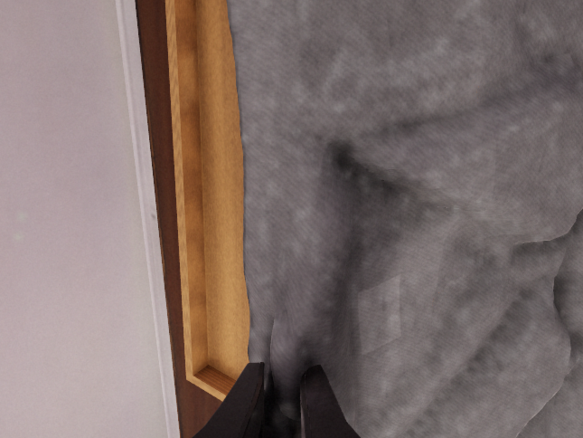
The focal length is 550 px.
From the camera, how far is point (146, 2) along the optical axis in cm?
37.3

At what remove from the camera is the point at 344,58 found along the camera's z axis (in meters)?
0.12

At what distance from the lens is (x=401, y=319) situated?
17.7 centimetres

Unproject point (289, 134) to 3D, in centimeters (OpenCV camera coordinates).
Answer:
(0.0, -2.0, 12.7)

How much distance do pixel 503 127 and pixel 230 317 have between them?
0.31 metres

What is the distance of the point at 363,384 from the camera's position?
18.4 cm

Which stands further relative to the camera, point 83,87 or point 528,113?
point 83,87

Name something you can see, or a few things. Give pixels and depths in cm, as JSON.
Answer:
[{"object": "wooden tray", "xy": [193, 227], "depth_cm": 38.8}]

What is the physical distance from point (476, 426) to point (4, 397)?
361 mm

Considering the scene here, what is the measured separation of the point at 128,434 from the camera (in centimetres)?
53.2

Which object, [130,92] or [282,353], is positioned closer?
[282,353]

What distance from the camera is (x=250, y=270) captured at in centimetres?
14.3

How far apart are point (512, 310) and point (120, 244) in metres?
0.36

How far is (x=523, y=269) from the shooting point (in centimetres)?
19.1

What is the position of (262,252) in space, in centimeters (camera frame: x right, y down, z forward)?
(-0.7, 0.8, 13.9)

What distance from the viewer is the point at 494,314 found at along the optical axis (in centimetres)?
19.0

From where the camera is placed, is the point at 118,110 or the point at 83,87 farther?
the point at 118,110

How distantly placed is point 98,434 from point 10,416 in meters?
0.10
